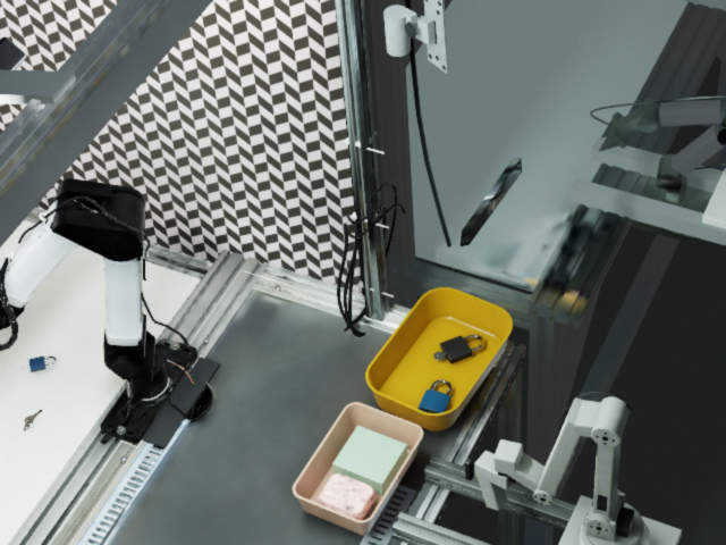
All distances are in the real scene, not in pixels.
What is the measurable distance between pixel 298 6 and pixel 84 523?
0.820m

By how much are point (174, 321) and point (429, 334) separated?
42.1 centimetres

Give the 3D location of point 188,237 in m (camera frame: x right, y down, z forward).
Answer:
(-0.299, -0.060, 2.776)

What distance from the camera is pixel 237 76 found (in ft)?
7.960

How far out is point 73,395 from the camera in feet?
8.380

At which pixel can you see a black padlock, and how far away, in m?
[453,349], 2.540 m

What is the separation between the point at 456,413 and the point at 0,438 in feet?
2.323

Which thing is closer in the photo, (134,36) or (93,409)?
(134,36)

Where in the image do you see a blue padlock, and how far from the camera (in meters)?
[432, 404], 2.467 meters

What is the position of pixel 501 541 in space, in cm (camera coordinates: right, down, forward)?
(25.1, 48.5, 291.8)

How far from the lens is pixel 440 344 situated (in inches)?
100.51

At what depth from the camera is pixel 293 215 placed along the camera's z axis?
260.4 centimetres

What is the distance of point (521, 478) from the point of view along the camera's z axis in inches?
85.77

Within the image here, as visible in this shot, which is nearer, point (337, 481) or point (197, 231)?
point (337, 481)

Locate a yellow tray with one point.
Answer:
(396,362)

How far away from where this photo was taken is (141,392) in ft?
8.214

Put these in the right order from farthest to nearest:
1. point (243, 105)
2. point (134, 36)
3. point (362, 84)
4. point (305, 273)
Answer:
1. point (305, 273)
2. point (243, 105)
3. point (362, 84)
4. point (134, 36)

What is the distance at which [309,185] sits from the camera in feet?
8.312

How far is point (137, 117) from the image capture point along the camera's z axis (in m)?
2.606

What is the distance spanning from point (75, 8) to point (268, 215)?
0.451 metres
